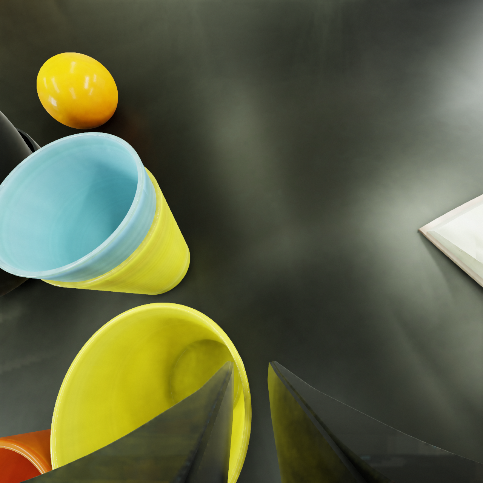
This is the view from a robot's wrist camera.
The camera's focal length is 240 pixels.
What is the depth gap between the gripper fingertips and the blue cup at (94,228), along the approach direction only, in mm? approximately 92 mm
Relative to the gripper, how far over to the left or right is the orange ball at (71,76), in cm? left: 17 cm
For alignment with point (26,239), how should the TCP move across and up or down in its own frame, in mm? left: 116 mm, up: 34 mm
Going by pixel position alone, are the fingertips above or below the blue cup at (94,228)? below
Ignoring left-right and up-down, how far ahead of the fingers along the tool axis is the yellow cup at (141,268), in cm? approximately 5 cm
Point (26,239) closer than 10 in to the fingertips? yes
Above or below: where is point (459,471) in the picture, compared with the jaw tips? below
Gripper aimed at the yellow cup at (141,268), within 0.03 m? no
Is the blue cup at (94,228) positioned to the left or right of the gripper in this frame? left
